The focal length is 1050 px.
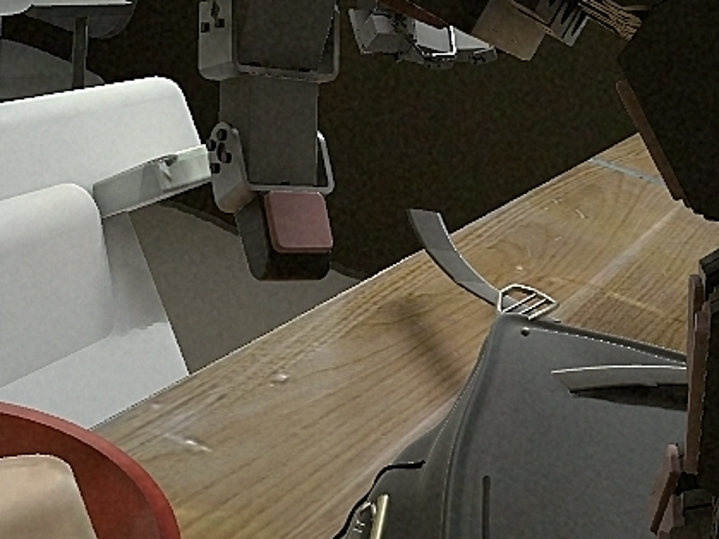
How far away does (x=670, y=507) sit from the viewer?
26.0 centimetres

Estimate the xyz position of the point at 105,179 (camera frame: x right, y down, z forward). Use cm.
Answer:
(-20.7, -7.3, 85.2)

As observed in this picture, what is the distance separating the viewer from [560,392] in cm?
43.4

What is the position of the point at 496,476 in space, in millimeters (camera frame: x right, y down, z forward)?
(47, 70, 356)

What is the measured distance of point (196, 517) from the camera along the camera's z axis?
42.5 centimetres

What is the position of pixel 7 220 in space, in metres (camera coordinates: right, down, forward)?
(-0.257, -0.036, 0.760)

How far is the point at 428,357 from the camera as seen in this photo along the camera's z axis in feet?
1.977

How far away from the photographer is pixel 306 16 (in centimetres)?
34.7

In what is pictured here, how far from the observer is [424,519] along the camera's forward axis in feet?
1.101

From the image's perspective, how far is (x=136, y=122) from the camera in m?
0.922

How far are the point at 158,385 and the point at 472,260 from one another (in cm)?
30.1

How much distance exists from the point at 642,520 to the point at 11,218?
54.7 cm

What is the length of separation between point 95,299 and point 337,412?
0.374m

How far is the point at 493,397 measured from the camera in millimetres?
407

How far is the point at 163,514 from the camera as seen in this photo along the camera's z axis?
34.9 cm
